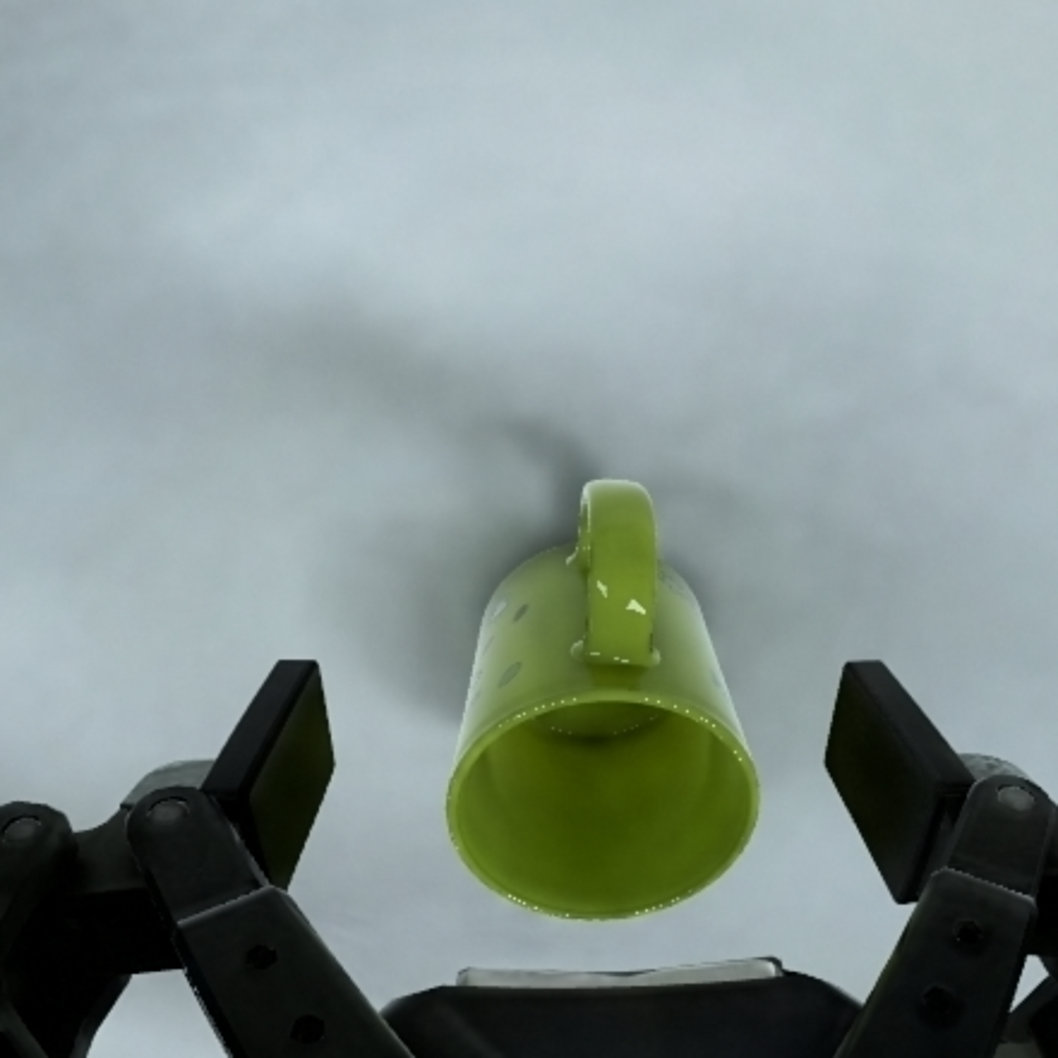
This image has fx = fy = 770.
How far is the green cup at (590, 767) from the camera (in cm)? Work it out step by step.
Actual span ≈ 12.0 cm
Endpoints: (520, 566), (642, 916)
Span in the image = √((642 - 520)² + (916 - 566)²) = 371 px
Depth = focal length × actual span / span in the image = 770 × 12.0 / 371 = 24.9 cm
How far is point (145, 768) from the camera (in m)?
0.32
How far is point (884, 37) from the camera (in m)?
0.19
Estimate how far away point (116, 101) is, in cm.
19.8
